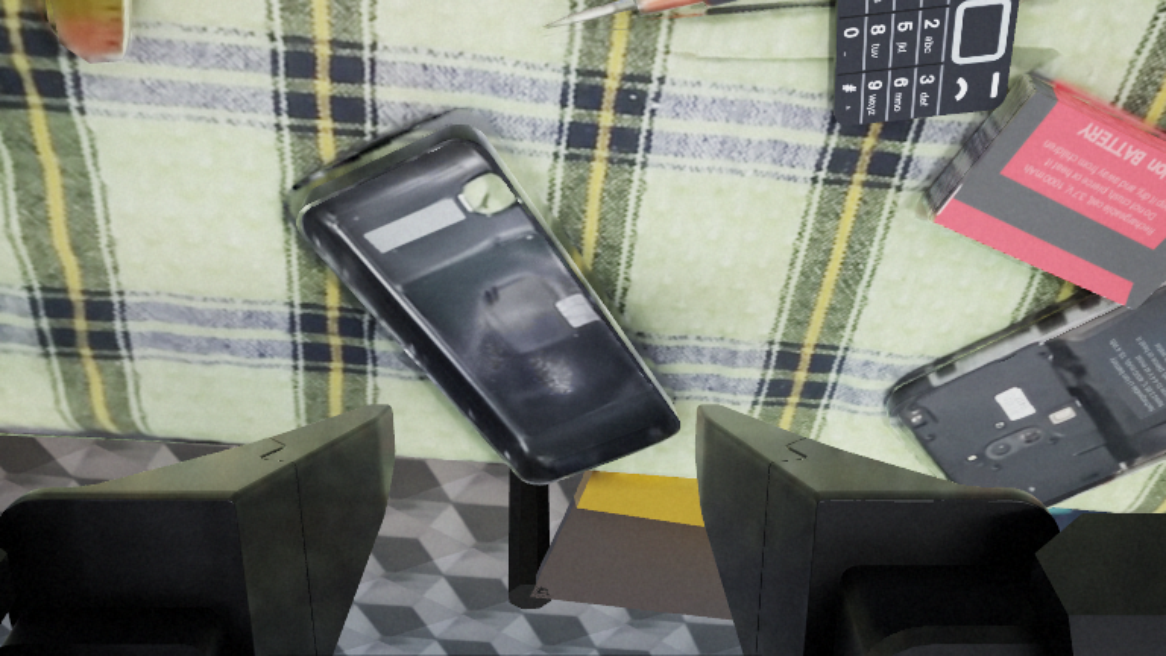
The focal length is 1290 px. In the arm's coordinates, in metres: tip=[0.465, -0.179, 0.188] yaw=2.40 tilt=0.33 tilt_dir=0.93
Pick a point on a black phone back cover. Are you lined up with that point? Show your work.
Black phone back cover: at (454, 258)
Going straight down, the gripper lands at: (538, 53)
Error right in the image ≈ -0.024 m
Error up in the image ≈ -0.061 m
Image right, in the arm's axes = (cos(yaw), sin(yaw)) = (cos(2.40), sin(2.40)) = (-0.737, 0.675)
Image up, in the arm's axes = (-sin(yaw), cos(yaw)) = (-0.675, -0.737)
Move = error right × image right + error up × image up = -0.024 × (-0.737, 0.675) + (-0.061) × (-0.675, -0.737) = (0.059, 0.029) m
Target = tip + move = (0.465, -0.179) + (0.059, 0.029) = (0.524, -0.150) m
Distance to move = √(0.059² + 0.029²) = 0.066 m
Lined up (within 0.02 m)? 0.066 ≥ 0.02, so no
